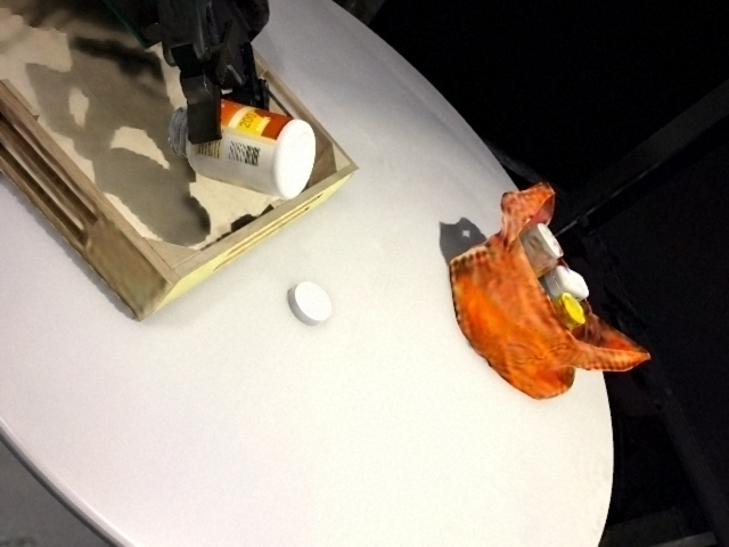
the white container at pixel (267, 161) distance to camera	13.7 inches
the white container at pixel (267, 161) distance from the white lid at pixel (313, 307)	6.4 inches
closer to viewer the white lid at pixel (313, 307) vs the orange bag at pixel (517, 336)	the white lid
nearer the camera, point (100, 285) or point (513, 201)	point (100, 285)
